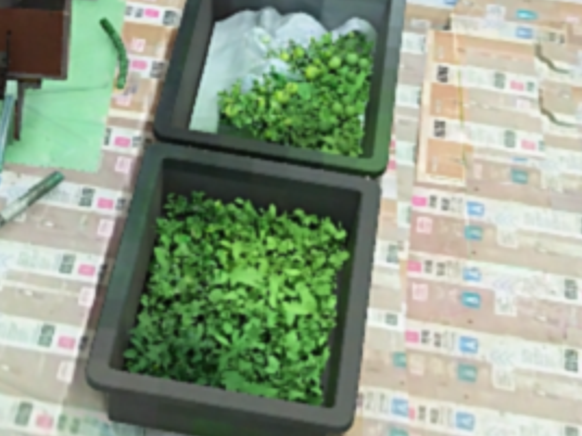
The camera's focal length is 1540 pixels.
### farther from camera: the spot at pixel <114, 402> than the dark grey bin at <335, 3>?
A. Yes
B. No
B

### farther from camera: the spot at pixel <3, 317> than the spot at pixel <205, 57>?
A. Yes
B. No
B

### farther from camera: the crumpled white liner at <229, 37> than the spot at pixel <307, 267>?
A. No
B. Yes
B

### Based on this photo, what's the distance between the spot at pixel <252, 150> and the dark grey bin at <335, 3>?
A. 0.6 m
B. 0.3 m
B

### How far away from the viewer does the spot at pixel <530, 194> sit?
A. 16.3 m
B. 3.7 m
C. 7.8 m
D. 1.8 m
D

